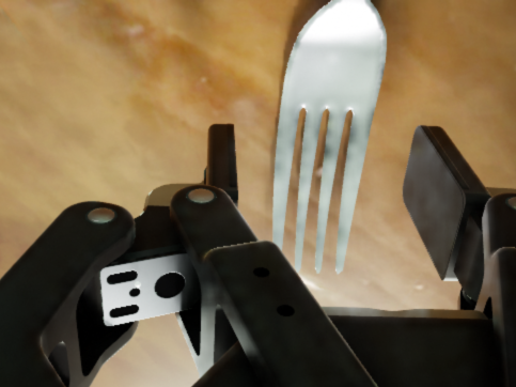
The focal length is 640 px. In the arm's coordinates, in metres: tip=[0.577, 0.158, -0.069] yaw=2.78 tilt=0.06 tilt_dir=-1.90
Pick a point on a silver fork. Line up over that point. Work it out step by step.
Silver fork: at (353, 63)
Spot straight below the gripper: (312, 135)
Gap right in the image ≈ 0.008 m
Gap up in the image ≈ 0.020 m
Image right, in the arm's axes = (cos(yaw), sin(yaw)) = (cos(2.78), sin(2.78)) = (-0.935, 0.354)
Image up, in the arm's axes = (-sin(yaw), cos(yaw)) = (-0.354, -0.935)
Move = gap right × image right + gap up × image up = 0.008 × (-0.935, 0.354) + 0.020 × (-0.354, -0.935) = (-0.015, -0.016) m
Goal = tip + move = (0.577, 0.158) + (-0.015, -0.016) = (0.562, 0.142) m
Length of the move = √((-0.015)² + (-0.016)²) = 0.022 m
Lined up before the move (within 0.02 m)? 0.022 ≥ 0.02, so no
